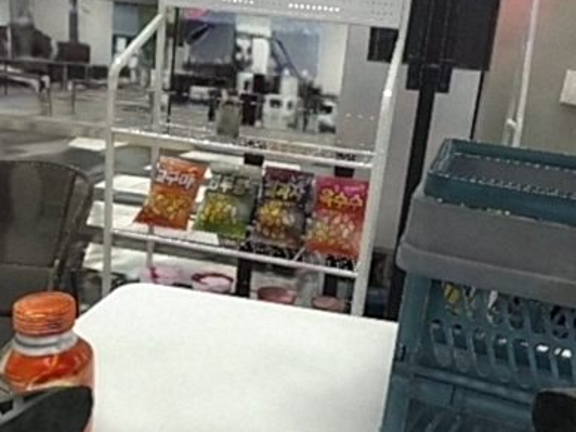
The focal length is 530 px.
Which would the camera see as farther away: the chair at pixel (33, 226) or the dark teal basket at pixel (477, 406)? the chair
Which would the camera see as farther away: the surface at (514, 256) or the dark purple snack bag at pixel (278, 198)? the dark purple snack bag at pixel (278, 198)
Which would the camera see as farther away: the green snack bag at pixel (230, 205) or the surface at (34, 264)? the surface at (34, 264)
